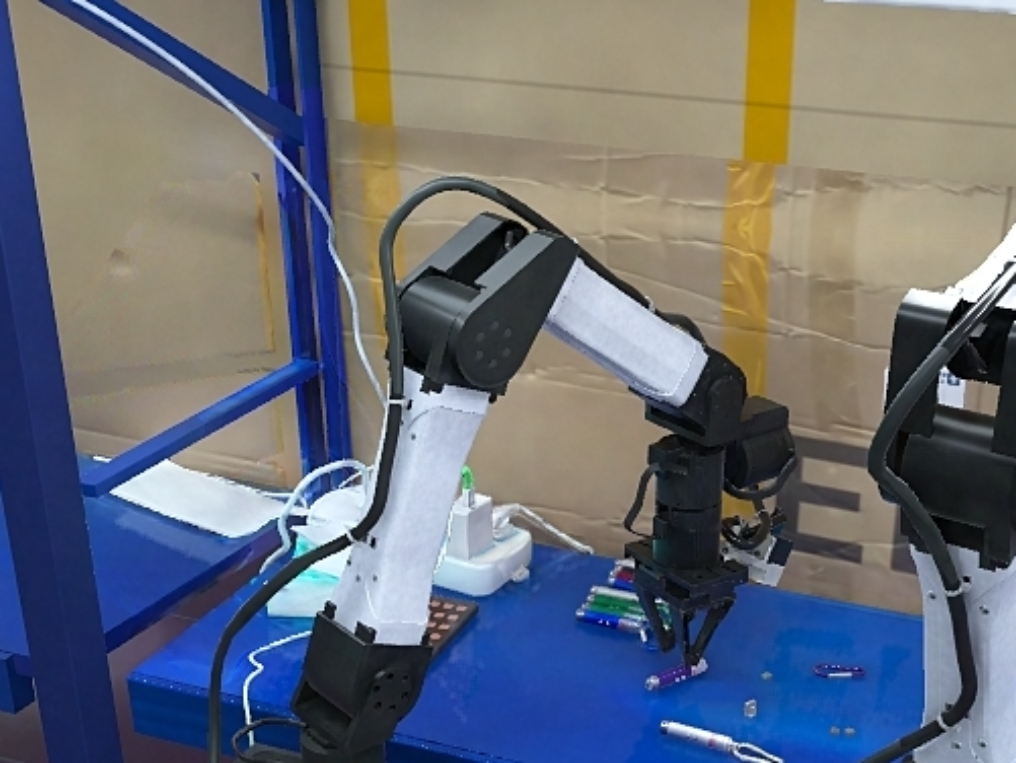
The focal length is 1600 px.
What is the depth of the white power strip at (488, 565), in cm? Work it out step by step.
Actual span ≈ 10.4 cm
Edges: (440, 586), (532, 548)
Span in pixels = √((532 − 440)² + (586 − 548)²) = 100 px
Depth = focal length × actual span ÷ span in pixels = 1600 × 10.4 ÷ 100 = 166.4 cm
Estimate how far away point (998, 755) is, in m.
0.993
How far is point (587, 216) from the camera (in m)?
1.524
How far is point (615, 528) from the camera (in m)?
1.662
